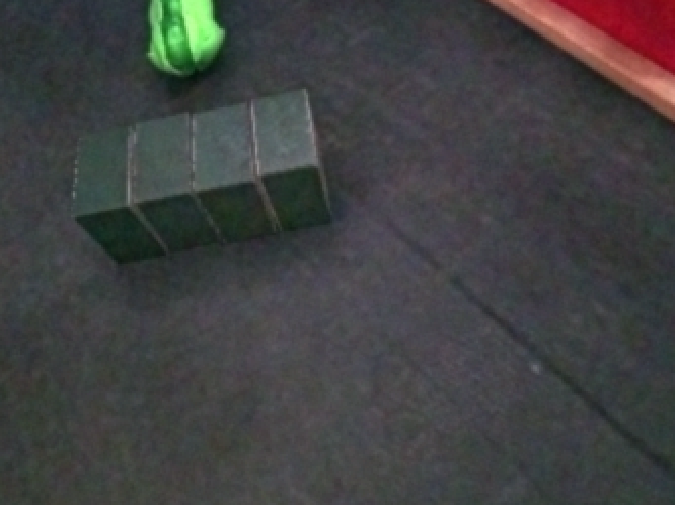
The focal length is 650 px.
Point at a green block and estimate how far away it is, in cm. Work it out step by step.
Position in the image: (98, 209)
Opposite edges: (92, 133), (128, 261)
Apparent size = sqrt((128 - 92)^2 + (261 - 133)^2) = 133 px
True size ≈ 5.0 cm
Depth = focal length * true size / apparent size = 650 * 5.0 / 133 = 24.4 cm
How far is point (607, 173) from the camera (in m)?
0.248
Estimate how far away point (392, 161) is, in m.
0.267
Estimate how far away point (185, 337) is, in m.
0.241
